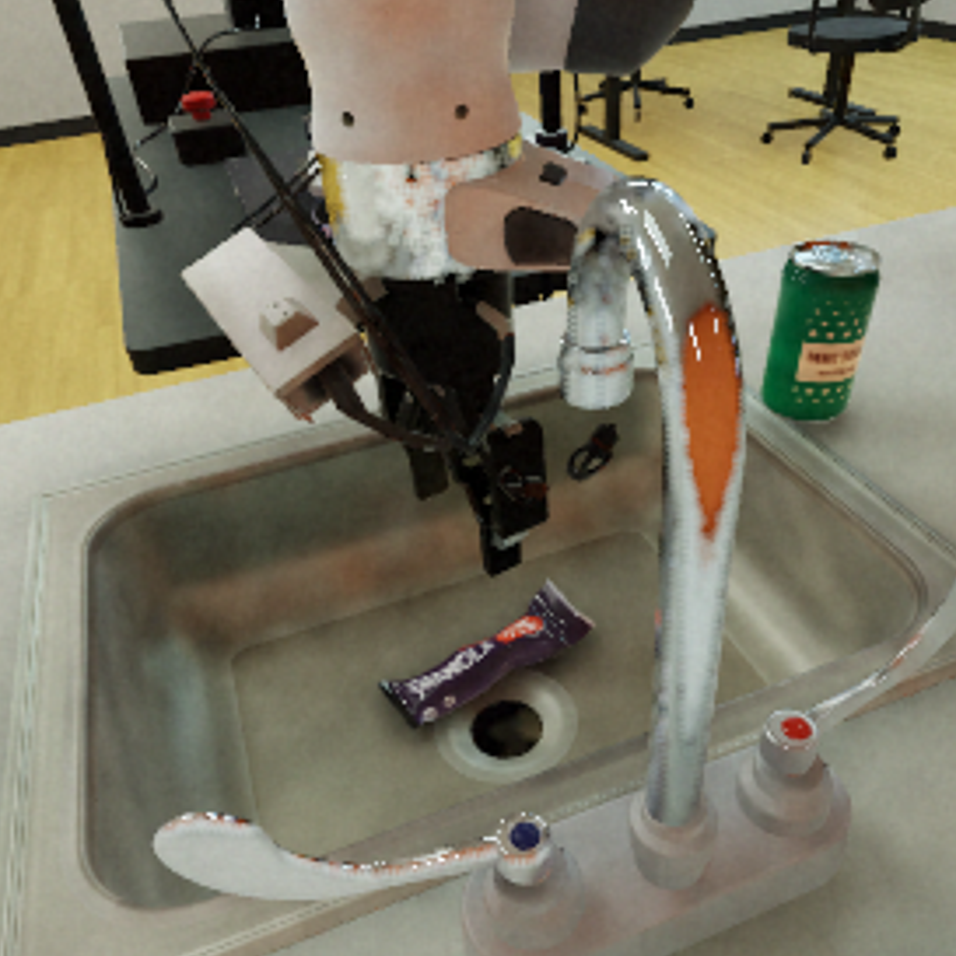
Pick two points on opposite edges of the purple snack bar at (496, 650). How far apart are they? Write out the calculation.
Actual size ≈ 13.3 cm
Endpoints: (399, 712), (570, 605)
Apparent size = √((570 - 399)² + (712 - 605)²) = 202 px
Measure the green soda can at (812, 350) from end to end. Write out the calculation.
Actual size ≈ 11.1 cm
Endpoints: (794, 423), (839, 242)
Apparent size = √((839 - 794)² + (423 - 242)²) = 187 px
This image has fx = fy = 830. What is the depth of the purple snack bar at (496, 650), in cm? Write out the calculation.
Distance from the camera = focal length × actual size / apparent size = 830 × 13.3 / 202 = 54.6 cm
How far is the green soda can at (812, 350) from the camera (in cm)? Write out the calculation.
Distance from the camera = focal length × actual size / apparent size = 830 × 11.1 / 187 = 49.3 cm
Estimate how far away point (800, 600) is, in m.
0.54
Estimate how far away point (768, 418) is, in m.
0.56
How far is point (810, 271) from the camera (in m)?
0.49
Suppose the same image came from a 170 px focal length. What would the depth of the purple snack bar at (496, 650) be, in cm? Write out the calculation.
Distance from the camera = focal length × actual size / apparent size = 170 × 13.3 / 202 = 11.2 cm
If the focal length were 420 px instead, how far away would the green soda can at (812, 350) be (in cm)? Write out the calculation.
Distance from the camera = focal length × actual size / apparent size = 420 × 11.1 / 187 = 24.9 cm
